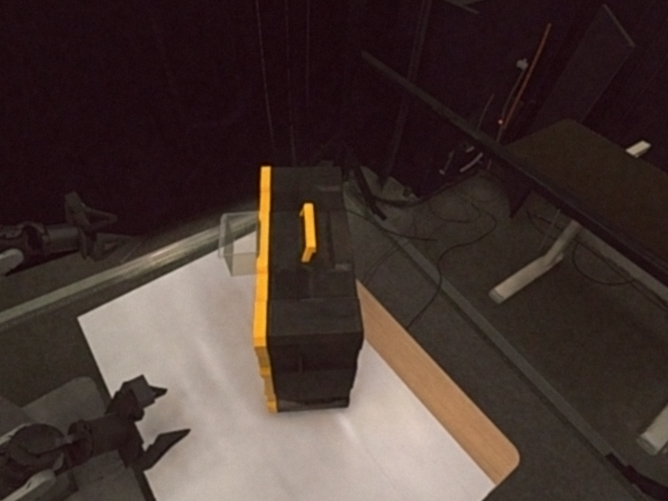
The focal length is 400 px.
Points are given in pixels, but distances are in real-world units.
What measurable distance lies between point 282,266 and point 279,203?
0.507 ft

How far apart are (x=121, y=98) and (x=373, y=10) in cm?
109.3

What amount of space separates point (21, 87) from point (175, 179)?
2.069 feet

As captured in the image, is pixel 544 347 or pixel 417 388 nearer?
pixel 417 388

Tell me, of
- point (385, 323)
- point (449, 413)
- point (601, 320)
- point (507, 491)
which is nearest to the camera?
point (449, 413)

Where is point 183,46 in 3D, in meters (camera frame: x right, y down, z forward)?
(-0.561, -0.761, 1.511)

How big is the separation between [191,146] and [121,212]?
1.389 ft

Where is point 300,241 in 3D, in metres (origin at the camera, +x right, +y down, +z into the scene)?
(-0.056, -0.015, 0.681)

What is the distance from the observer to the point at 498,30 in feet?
5.609

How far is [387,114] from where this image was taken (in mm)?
2020

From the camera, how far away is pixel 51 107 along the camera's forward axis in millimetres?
1393

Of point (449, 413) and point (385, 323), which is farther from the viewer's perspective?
point (385, 323)

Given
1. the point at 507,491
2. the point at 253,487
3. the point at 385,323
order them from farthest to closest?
1. the point at 507,491
2. the point at 385,323
3. the point at 253,487

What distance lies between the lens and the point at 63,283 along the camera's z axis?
1734mm

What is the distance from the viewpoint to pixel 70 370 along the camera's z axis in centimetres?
149.3

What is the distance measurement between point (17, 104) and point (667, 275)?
203.0cm

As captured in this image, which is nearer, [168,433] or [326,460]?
[168,433]

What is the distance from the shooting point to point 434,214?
2.118m

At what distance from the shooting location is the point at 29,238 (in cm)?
168.6

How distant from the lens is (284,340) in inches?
22.39

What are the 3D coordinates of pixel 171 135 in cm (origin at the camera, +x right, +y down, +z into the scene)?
(-67.5, -47.9, 168.9)

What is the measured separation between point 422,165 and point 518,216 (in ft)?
2.044

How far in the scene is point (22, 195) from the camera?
154.4 cm
